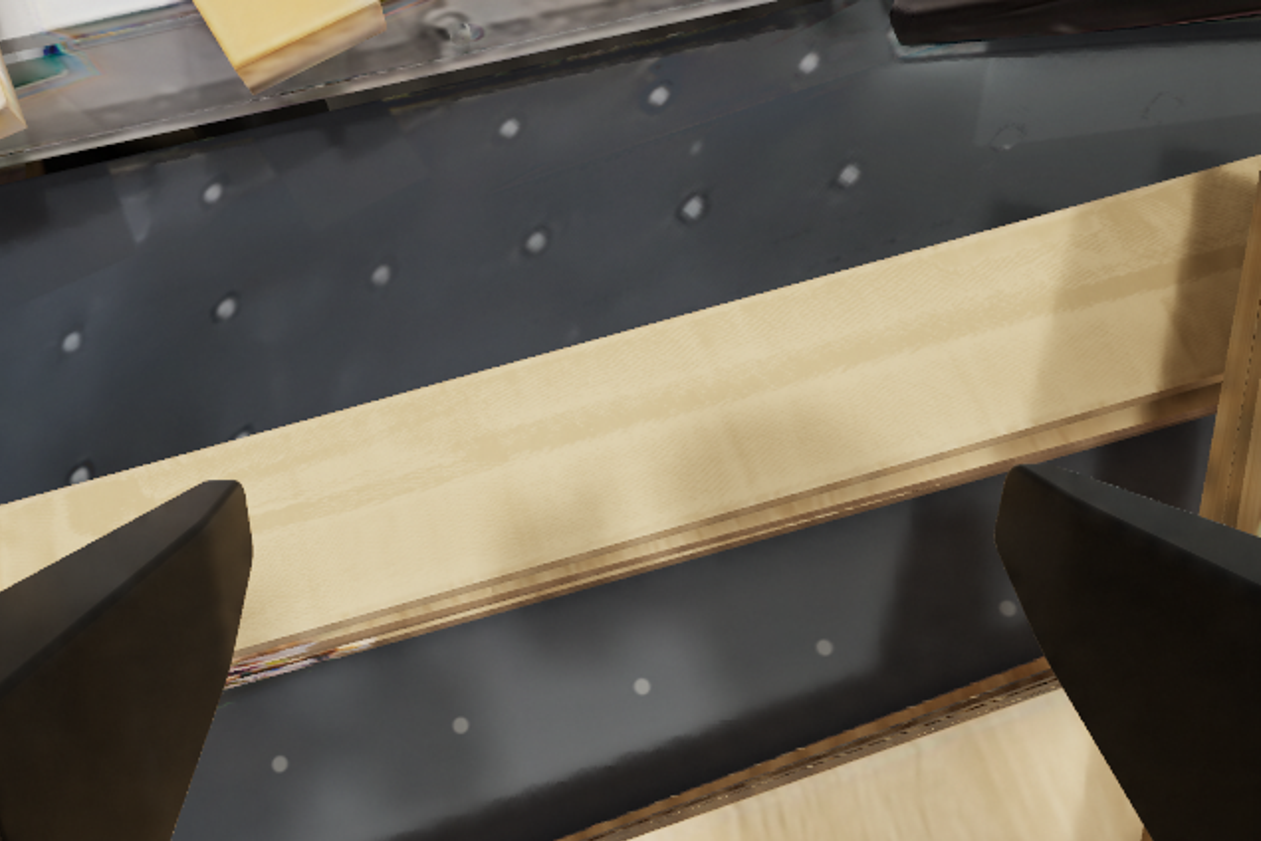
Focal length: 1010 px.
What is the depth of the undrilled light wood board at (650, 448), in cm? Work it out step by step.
True size ≈ 9.1 cm
Edge pixels: (618, 333), (674, 535)
Apparent size = √((674 - 618)² + (535 - 333)²) = 210 px
Depth = focal length × true size / apparent size = 1010 × 9.1 / 210 = 43.8 cm
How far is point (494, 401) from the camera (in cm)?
43.3
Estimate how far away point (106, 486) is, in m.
0.435
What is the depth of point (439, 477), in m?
0.424
